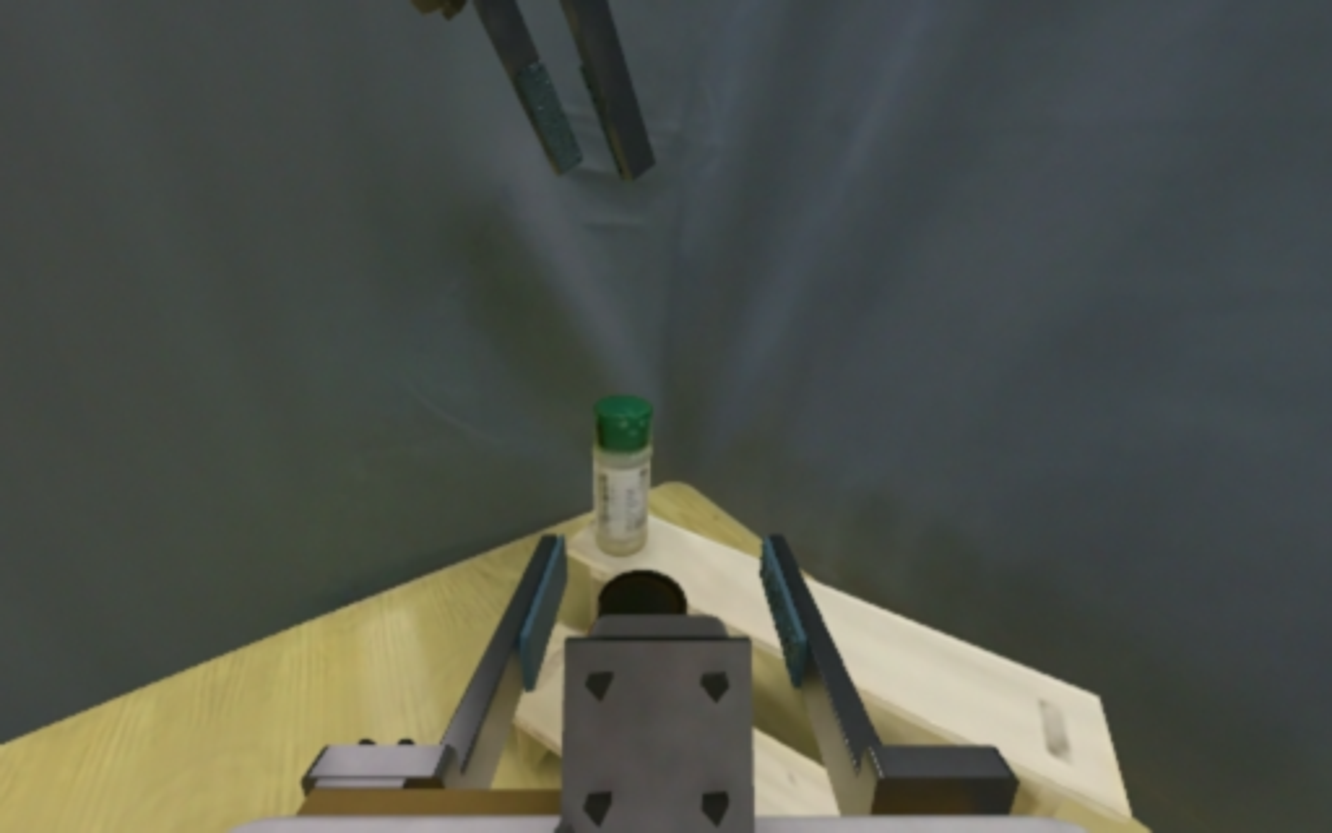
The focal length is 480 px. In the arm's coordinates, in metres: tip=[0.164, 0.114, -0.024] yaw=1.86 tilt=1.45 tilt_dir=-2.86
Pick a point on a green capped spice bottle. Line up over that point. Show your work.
Green capped spice bottle: pixel (623, 475)
Going straight down, the gripper lands at: (657, 654)
Gap right in the picture ≈ -0.023 m
Gap up in the picture ≈ 0.090 m
Picture right, in the arm's axes = (cos(yaw), sin(yaw)) = (cos(1.86), sin(1.86)) = (-0.285, 0.958)
Picture up, in the arm's axes = (-sin(yaw), cos(yaw)) = (-0.958, -0.285)
Move = gap right × picture right + gap up × picture up = -0.023 × (-0.285, 0.958) + 0.090 × (-0.958, -0.285) = (-0.080, -0.048) m
New position = tip + move = (0.164, 0.114) + (-0.080, -0.048) = (0.084, 0.066) m
Length of the move = √((-0.080)² + (-0.048)²) = 0.093 m
Lined up before moving (within 0.02 m)? 0.093 ≥ 0.02, so no
